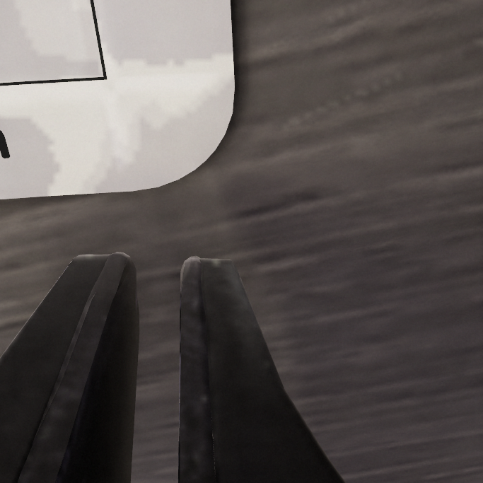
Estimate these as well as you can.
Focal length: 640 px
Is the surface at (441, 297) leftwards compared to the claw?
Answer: no
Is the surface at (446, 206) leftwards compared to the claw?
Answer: no
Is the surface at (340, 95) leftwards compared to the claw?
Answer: no
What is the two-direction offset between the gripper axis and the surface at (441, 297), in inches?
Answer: right by 1.9 inches, down by 0.6 inches
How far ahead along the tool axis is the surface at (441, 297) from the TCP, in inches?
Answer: around 1.5 inches
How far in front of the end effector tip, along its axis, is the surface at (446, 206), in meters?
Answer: around 0.033 meters
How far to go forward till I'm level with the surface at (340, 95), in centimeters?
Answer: around 2.9 centimeters
